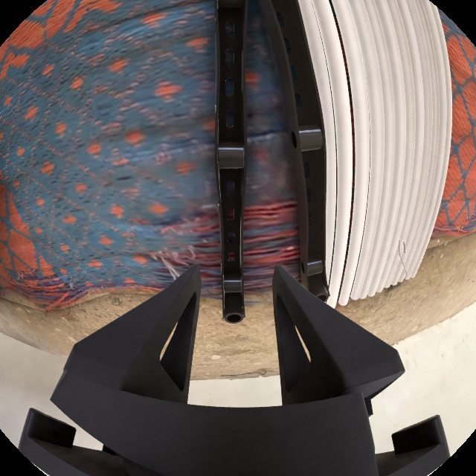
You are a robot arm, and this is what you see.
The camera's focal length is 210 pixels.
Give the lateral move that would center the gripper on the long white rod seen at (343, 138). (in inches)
3.1 inches to the right.

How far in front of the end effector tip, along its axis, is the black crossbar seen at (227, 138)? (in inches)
2.7 inches.

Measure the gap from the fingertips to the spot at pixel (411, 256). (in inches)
9.6 inches.

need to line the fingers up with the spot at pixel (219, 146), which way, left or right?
Left.

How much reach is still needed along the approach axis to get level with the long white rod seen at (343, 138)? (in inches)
2.6 inches.

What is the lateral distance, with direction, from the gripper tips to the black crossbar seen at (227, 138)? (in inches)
0.3 inches to the left.

